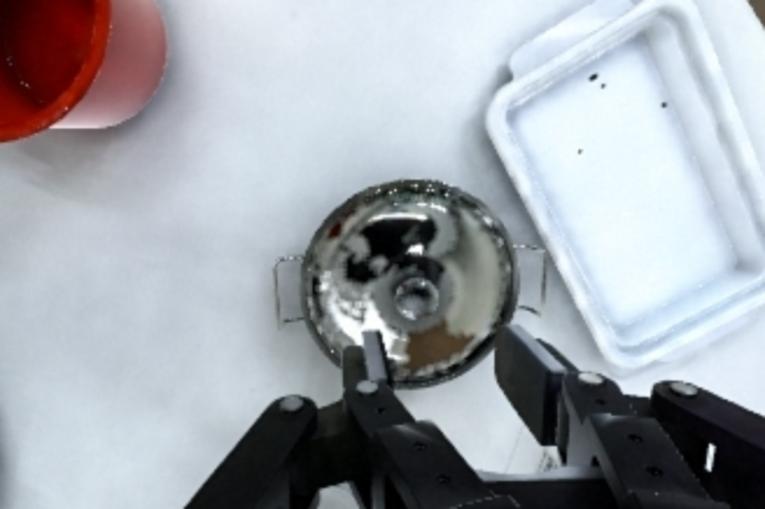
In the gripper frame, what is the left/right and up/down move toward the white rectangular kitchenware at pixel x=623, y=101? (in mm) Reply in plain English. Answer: Approximately 107mm right and 88mm up.
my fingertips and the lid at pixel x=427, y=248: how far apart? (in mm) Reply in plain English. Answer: Estimated at 56mm.
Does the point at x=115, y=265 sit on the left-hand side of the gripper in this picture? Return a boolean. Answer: True
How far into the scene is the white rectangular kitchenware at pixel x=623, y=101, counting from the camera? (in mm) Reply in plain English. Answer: Roughly 234mm.
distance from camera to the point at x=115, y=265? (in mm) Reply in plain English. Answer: I'd say 252mm.
